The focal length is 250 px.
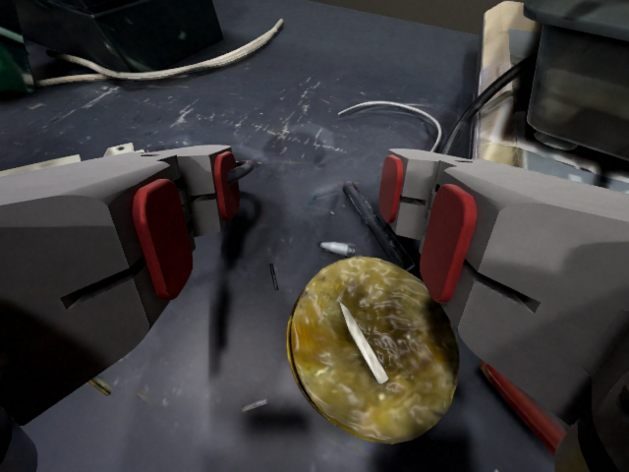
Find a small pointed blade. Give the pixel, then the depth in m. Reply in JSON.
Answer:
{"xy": [379, 374], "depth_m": 0.094}

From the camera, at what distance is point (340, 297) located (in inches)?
4.63

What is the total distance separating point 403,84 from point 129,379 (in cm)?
34.0

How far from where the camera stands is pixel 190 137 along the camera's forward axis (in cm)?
21.3

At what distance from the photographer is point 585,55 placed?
0.080m

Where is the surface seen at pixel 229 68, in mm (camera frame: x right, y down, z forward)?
(-99, -195, 286)

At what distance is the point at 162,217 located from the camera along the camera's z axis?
0.201 ft

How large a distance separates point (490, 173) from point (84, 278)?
0.095 m

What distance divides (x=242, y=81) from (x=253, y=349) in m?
0.275

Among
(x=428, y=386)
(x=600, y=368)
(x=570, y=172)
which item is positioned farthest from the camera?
(x=570, y=172)

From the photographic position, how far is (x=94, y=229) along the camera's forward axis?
1.77 inches

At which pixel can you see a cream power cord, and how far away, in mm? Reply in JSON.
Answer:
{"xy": [89, 77], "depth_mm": 256}

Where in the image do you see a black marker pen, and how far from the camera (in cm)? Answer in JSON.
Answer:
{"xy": [401, 261], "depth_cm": 14.0}

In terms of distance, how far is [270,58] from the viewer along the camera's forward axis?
30.2 cm

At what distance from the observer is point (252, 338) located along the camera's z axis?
0.124 metres

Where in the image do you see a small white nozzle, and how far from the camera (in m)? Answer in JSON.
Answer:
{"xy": [348, 249], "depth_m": 0.146}

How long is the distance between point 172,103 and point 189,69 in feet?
0.172

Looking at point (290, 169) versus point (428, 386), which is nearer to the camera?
point (428, 386)

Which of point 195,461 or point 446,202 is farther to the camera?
point 195,461

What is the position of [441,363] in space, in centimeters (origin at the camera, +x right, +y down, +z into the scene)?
(5.1, 5.1, 9.9)

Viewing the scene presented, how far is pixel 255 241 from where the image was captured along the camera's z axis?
15.6cm
